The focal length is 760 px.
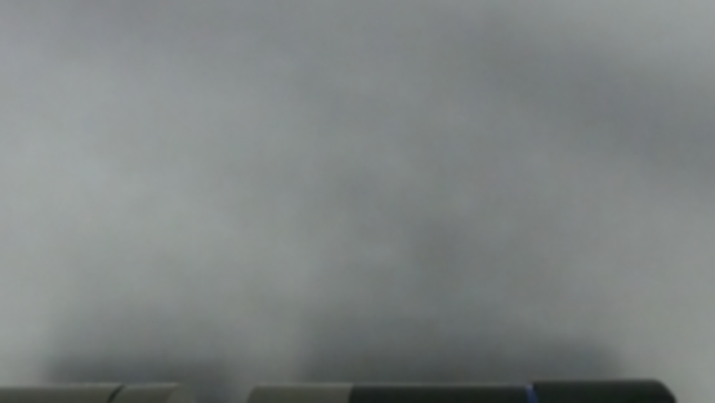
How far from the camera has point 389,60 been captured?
7.07 inches

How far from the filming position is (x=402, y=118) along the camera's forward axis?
177 millimetres

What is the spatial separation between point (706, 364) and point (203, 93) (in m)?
0.130

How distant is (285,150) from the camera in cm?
17.8

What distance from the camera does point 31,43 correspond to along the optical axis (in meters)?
0.188

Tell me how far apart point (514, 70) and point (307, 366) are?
3.25 inches

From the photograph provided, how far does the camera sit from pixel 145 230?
0.177 meters

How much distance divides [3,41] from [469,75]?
0.107 m

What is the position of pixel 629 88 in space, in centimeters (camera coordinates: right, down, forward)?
(6.4, -2.6, 17.3)

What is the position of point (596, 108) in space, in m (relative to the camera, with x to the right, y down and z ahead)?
(0.056, -0.022, 0.173)

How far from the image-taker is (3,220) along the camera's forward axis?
18.0 cm

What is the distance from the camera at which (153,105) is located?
18.3 cm

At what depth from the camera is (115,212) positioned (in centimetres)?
17.8

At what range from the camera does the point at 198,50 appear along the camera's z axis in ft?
0.605

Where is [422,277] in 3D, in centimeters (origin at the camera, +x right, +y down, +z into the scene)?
(1.5, 1.7, 16.9)
